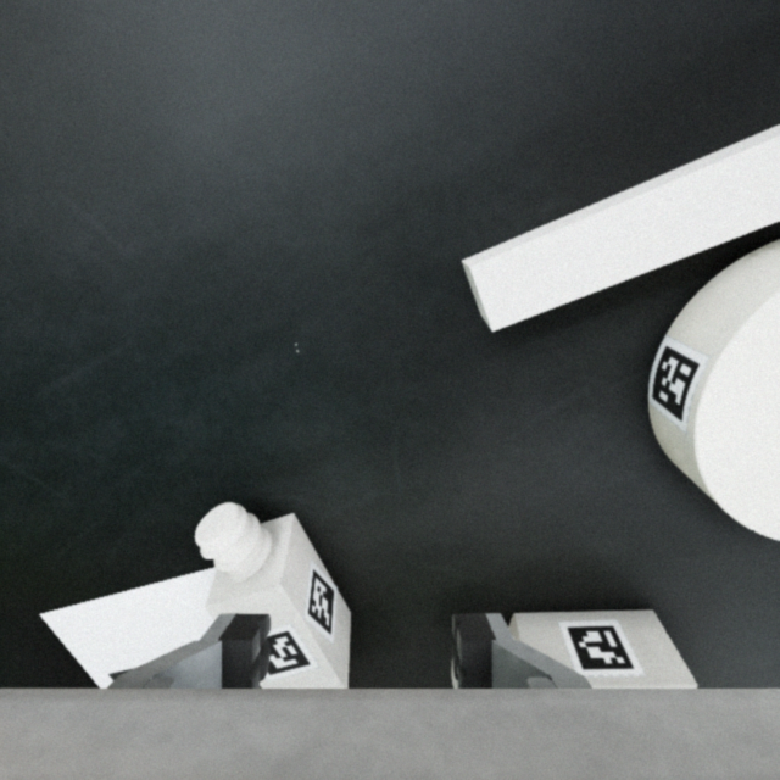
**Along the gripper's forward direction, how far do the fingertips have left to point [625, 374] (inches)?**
About 0.8 in.

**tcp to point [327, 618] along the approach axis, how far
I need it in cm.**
5.0 cm forward.

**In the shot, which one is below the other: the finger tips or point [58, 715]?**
Point [58, 715] appears below the finger tips in the shot.

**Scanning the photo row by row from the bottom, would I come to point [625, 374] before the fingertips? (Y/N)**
N.

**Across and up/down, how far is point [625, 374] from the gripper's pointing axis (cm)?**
You'd move 9.5 cm right and 8.2 cm up.

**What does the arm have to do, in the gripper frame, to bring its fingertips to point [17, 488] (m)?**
Move the gripper 0.163 m left, 0.032 m up and 0.063 m forward.

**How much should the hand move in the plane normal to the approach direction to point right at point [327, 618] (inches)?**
The sideways and vertical offset from the gripper's axis to point [327, 618] is 0.7 in left and 0.8 in down.

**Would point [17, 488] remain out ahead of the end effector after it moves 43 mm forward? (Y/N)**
Y

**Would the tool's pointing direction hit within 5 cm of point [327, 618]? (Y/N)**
Y

